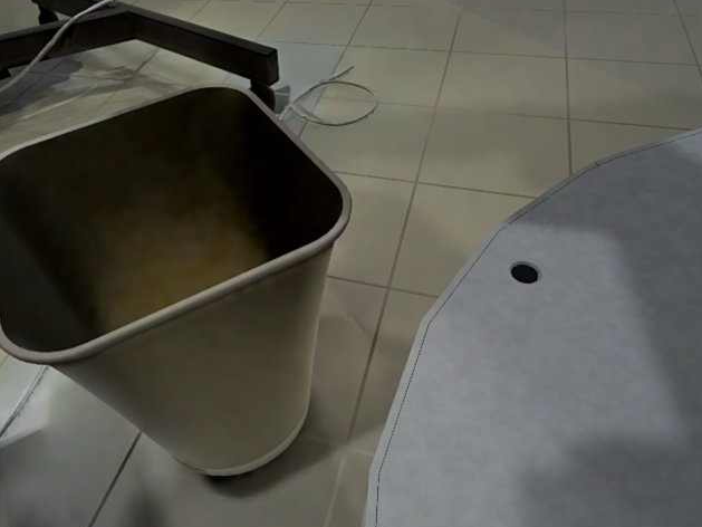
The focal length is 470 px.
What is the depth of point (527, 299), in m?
0.19
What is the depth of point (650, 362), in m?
0.17
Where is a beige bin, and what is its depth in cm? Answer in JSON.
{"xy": [144, 223], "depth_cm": 40.2}
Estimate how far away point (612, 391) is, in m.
0.16
